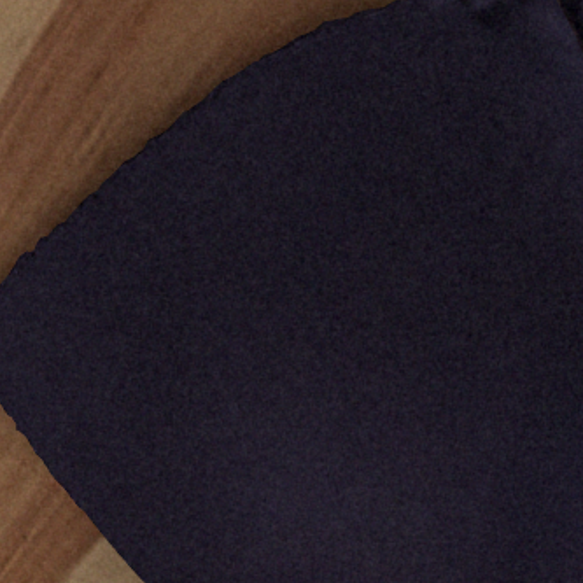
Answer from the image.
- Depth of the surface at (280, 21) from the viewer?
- 82 millimeters.
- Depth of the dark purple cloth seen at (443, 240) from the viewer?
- 76 millimeters.
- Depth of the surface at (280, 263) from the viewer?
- 82 millimeters.
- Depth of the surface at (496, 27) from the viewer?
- 65 millimeters.
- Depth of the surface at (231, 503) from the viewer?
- 96 millimeters.
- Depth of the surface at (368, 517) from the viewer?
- 92 millimeters.
